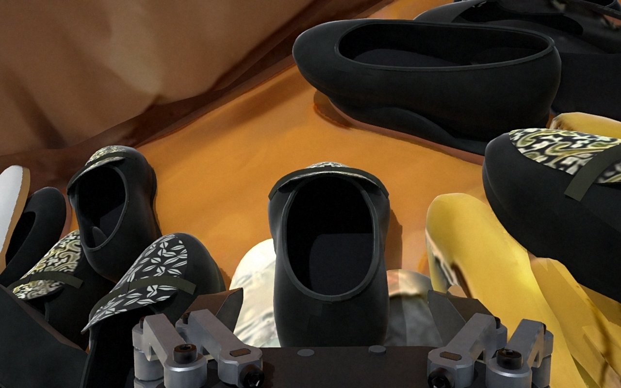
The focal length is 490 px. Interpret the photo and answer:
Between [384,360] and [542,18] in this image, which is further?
[542,18]

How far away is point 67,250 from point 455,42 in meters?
0.388

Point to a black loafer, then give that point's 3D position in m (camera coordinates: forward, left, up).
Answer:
[104,198], at (0.551, 0.232, -0.005)

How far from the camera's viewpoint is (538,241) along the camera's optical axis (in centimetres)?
24.4

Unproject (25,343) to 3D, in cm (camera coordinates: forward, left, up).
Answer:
(34.5, 20.1, -10.6)

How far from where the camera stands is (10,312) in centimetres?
35.7

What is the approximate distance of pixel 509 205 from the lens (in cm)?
25.9

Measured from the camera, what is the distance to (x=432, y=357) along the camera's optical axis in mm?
120

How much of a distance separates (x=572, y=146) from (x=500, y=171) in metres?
0.037

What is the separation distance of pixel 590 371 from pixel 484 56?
0.847 feet

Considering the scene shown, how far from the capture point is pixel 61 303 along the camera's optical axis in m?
0.400

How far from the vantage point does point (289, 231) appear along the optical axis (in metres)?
0.358

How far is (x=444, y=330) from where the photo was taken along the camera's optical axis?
0.194 metres

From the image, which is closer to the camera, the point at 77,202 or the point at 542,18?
the point at 542,18

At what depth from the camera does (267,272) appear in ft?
1.070

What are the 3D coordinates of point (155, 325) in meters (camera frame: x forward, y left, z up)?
(0.140, 0.044, -0.038)

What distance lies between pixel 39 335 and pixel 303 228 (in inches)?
8.03
